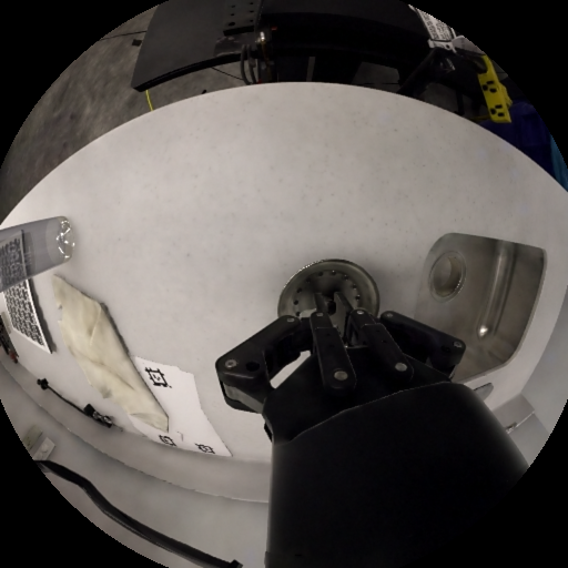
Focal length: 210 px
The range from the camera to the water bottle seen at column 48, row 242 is 5.5 inches.
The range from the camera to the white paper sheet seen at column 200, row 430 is 12.3 inches.
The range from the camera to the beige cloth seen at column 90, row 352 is 9.6 inches.
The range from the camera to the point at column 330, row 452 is 1.3 inches.
